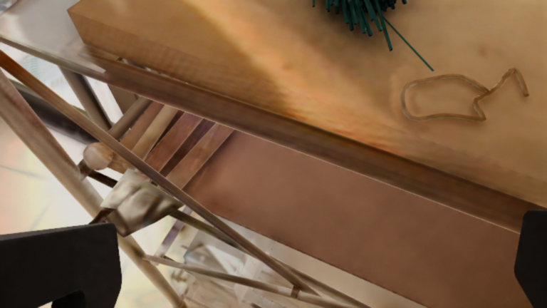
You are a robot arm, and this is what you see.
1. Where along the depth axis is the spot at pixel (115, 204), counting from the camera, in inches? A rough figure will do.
I'd say 16 inches.
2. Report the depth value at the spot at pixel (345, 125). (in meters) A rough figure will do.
The spot at pixel (345, 125) sits about 0.14 meters away.
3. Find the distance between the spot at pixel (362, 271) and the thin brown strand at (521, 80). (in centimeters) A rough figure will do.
I get 29 centimeters.
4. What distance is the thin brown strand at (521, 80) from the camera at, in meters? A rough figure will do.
Roughly 0.14 meters from the viewpoint.
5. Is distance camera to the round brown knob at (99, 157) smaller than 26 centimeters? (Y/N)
N
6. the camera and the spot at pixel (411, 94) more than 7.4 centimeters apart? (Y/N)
Y
